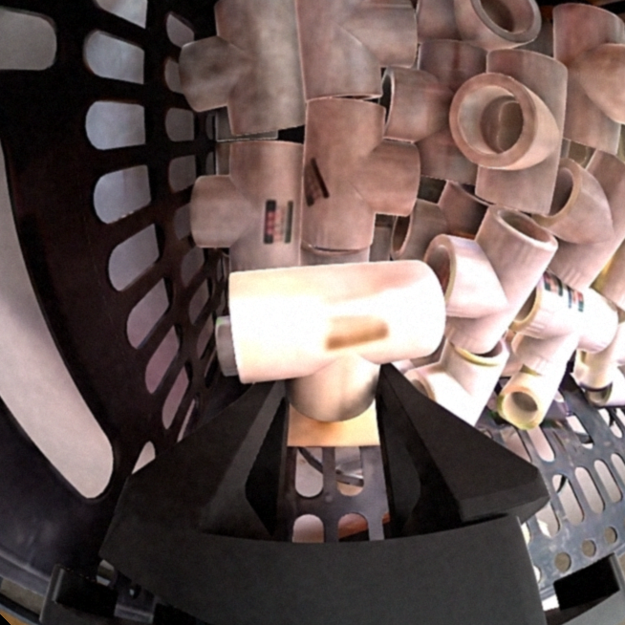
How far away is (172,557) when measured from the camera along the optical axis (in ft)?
0.113

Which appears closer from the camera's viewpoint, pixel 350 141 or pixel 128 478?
pixel 128 478

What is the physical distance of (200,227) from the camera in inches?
4.76

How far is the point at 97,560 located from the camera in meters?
0.051

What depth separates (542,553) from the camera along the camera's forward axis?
86 millimetres

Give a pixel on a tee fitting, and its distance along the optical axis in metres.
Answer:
(267, 64), 0.089 metres

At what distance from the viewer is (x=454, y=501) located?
39 mm

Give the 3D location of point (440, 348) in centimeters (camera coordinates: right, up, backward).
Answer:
(6.8, -1.9, -15.5)

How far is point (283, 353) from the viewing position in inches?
3.13

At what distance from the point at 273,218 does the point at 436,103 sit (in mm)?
80

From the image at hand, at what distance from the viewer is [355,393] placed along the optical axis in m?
0.093

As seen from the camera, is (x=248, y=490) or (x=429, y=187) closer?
(x=248, y=490)

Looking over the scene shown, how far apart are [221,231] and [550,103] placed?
138 mm

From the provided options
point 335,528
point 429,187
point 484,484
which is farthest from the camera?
point 429,187

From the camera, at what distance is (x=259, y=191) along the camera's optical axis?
0.116 metres

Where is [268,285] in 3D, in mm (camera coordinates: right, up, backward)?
(-12, 7, -81)

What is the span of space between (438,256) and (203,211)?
0.335ft

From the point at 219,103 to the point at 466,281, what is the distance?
12.2 cm
